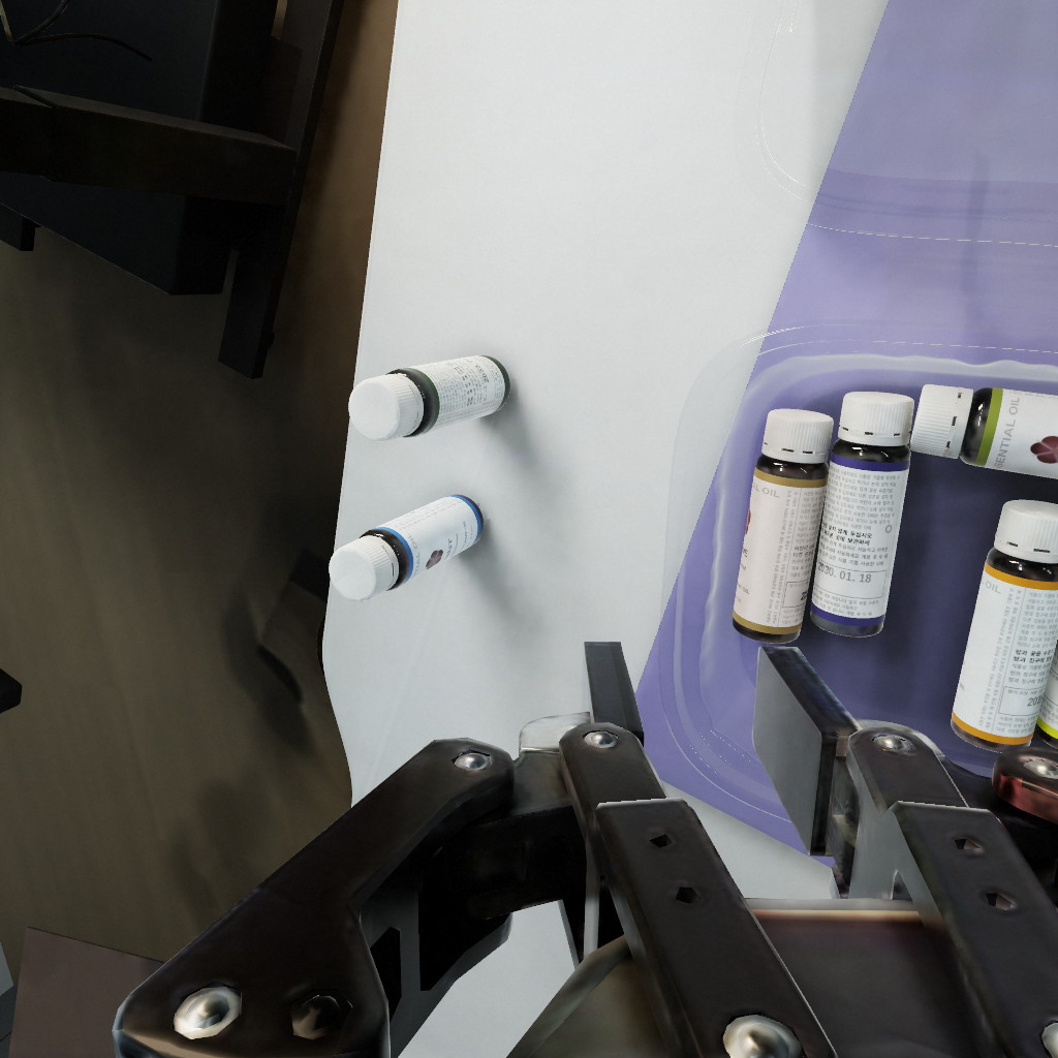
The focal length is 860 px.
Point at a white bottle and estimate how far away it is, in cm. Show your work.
Position in the image: (846, 549)
Endpoints: (846, 636), (872, 445)
Size in pixels = sqrt((872 - 846)^2 + (636 - 445)^2) = 193 px
Physical size ≈ 6.4 cm
Depth = focal length * physical size / size in pixels = 860 * 6.4 / 193 = 28.5 cm
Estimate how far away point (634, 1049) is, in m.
0.075
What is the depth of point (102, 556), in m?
1.632
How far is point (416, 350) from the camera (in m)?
0.358
